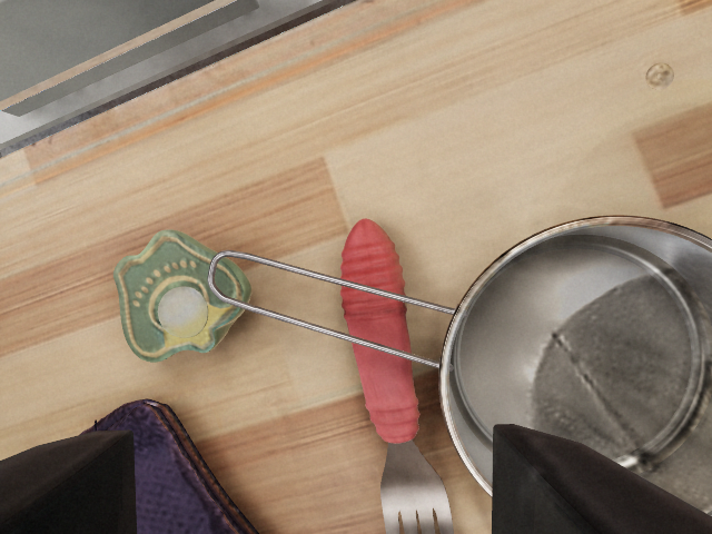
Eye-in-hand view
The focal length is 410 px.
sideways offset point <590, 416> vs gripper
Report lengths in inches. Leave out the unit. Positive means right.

3

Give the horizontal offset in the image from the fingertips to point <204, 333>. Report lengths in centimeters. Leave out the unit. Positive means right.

-4

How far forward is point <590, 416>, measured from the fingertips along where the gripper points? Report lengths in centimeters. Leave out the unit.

8

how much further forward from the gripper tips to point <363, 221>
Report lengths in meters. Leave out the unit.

0.08

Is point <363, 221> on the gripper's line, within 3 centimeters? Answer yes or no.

No.

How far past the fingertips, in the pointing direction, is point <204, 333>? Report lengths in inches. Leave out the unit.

3

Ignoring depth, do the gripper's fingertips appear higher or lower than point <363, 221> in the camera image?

Lower.

